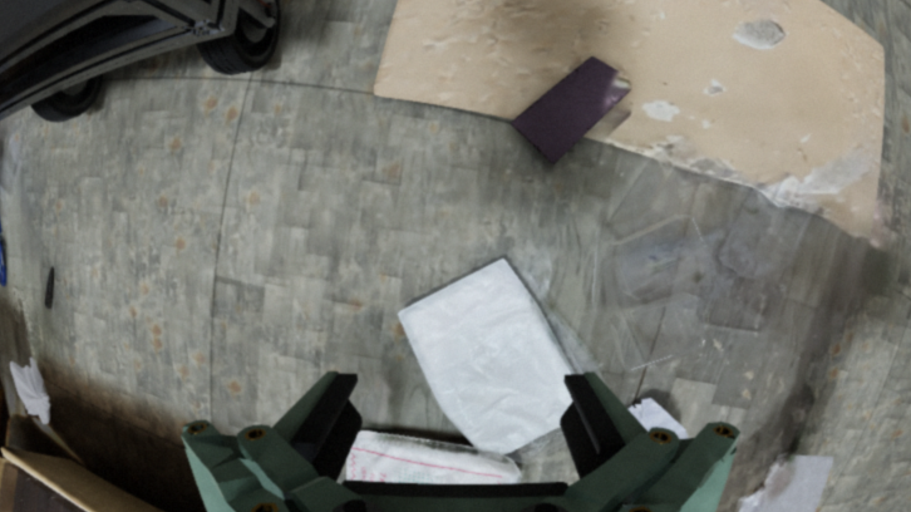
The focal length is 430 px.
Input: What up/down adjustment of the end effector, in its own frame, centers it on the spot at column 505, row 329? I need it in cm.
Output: down by 8 centimetres
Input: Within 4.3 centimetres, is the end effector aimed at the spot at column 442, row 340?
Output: no
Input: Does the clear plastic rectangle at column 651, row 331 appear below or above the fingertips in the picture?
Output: above
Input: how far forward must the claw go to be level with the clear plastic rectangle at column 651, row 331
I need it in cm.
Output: 33 centimetres
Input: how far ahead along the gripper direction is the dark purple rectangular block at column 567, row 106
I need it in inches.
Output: 14 inches
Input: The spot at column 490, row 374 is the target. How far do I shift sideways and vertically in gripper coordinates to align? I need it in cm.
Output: right by 3 centimetres, down by 14 centimetres
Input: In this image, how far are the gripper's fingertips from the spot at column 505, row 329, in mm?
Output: 357 millimetres
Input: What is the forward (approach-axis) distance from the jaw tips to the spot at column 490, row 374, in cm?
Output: 35 centimetres
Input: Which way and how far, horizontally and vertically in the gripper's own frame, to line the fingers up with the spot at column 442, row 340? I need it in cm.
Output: left by 3 centimetres, down by 10 centimetres
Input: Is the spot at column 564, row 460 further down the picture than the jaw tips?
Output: yes
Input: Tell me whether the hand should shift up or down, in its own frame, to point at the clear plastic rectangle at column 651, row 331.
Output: down
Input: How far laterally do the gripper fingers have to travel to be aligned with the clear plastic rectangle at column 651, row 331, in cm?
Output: right by 23 centimetres
